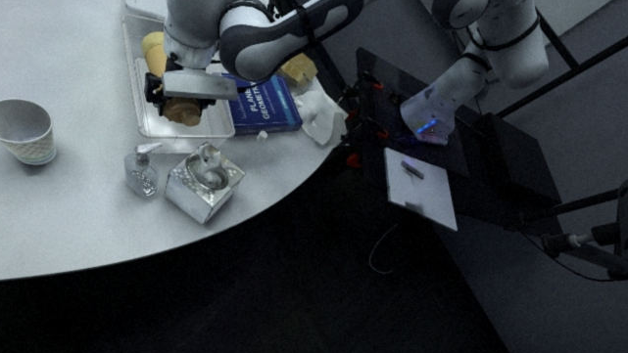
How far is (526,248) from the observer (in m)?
1.654

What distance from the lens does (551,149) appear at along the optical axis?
4.724ft

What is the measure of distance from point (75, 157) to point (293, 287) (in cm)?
112.3

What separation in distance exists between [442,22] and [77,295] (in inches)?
56.45

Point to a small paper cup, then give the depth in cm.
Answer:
(8,126), 56.3 cm

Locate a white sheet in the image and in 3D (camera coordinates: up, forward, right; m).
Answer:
(319, 111), at (0.224, 1.053, 0.027)

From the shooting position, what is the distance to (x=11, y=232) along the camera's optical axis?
54.0cm

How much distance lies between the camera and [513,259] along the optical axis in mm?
1725

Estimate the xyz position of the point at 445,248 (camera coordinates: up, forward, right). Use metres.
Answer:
(-0.540, 2.056, 0.969)

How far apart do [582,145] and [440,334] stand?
4.447 feet

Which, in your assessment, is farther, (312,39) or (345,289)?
(345,289)

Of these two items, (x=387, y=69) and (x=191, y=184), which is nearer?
(x=191, y=184)

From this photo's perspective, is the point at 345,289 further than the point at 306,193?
Yes

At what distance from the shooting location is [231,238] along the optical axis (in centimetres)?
144.3

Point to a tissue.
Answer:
(208,170)

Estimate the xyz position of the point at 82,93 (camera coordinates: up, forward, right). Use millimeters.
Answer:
(188, 705, -530)

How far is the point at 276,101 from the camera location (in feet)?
3.046

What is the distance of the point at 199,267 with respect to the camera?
131.7 centimetres

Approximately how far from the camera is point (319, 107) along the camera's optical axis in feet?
3.482

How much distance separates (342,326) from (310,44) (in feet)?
4.785

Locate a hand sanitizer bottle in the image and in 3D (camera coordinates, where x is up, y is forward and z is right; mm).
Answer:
(136,175), at (-2, 589, -348)
